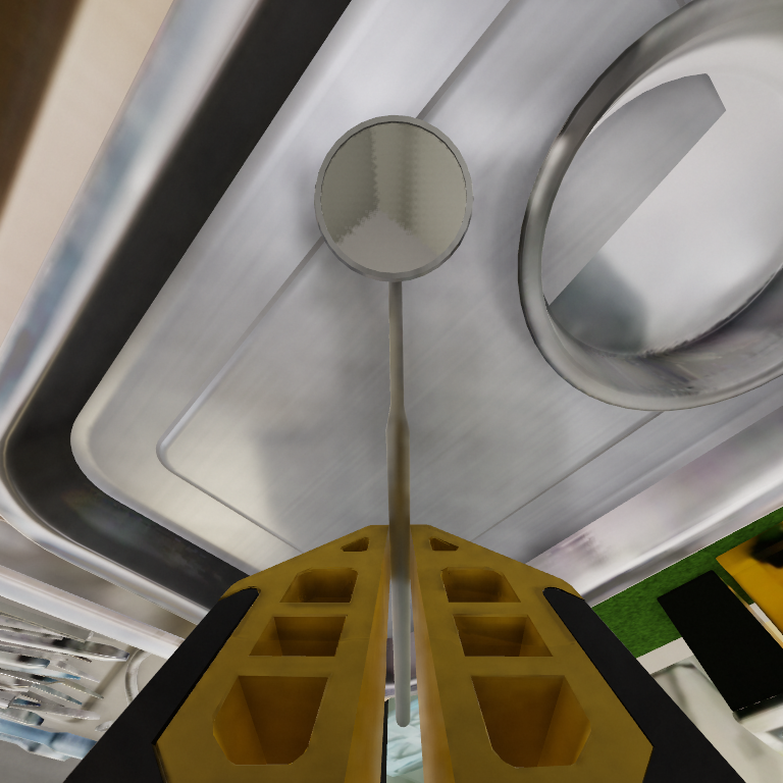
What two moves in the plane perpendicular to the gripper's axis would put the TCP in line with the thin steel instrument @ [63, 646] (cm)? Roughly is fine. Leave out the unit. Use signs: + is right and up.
(-15, -10)
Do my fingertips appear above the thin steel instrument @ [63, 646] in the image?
yes
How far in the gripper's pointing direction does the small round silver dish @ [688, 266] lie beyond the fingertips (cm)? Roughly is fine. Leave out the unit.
3
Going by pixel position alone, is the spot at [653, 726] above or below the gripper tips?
below
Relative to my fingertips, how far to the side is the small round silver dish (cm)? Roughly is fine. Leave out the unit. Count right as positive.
+7
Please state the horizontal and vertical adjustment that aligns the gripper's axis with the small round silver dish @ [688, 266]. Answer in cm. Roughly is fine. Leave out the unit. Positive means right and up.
(+7, +6)
